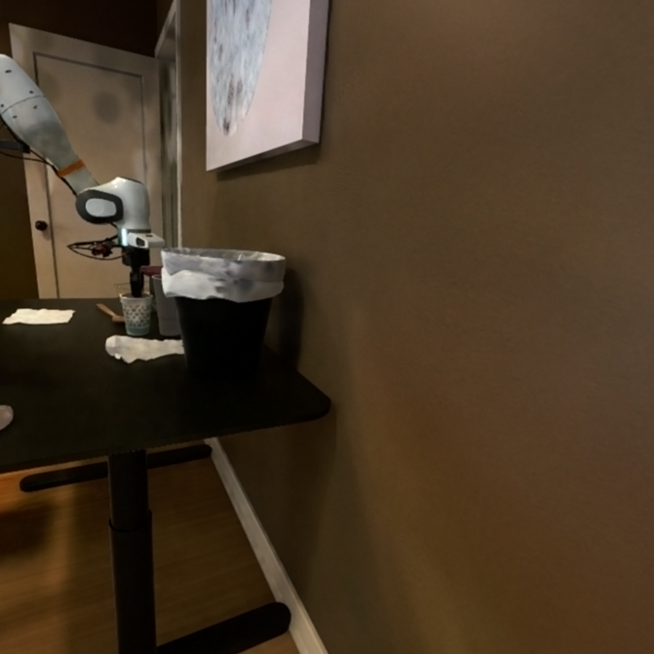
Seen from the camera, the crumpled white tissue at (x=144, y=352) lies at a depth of 106.1 cm.
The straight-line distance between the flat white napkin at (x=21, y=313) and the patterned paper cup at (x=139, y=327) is 45.9 cm.
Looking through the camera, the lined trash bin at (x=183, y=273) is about 83.1 cm away.
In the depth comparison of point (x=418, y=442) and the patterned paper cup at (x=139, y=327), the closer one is point (x=418, y=442).
